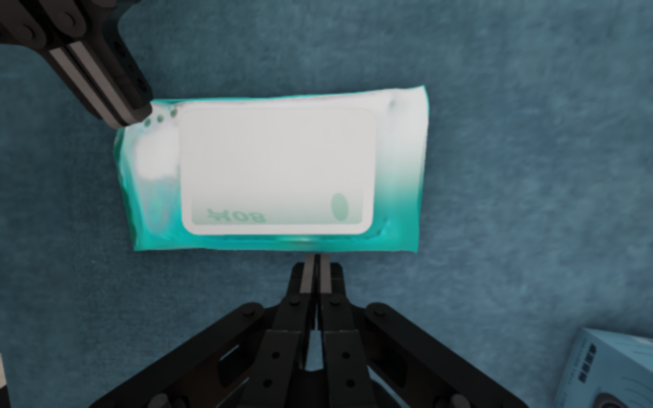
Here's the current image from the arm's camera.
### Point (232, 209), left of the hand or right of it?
Left.

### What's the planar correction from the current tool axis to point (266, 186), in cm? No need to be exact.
Left 3 cm and up 5 cm.

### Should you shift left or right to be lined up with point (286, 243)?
Left.

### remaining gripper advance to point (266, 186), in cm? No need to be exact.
1 cm.

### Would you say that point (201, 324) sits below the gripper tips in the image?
Yes.

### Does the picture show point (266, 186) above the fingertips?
Yes.

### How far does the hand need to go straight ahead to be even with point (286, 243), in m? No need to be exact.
0.01 m.

